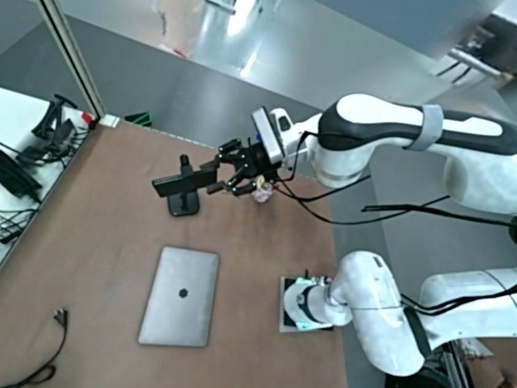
> Report the depth value at the black phone at (174, 188). Report lengths in centimetres. Reply in plain English.
The camera is 46.1 cm from the black phone at (174, 188).
> How wide must the gripper open to fit around the grey laptop (centimetres)? Reply in plain English.
Close to 21.2 cm.
> Not the pixel distance, the real one: how far is the black phone at (174, 188) from the grey laptop at (175, 289) (centimetres)? Reply in plain English.
I get 38.2 cm.
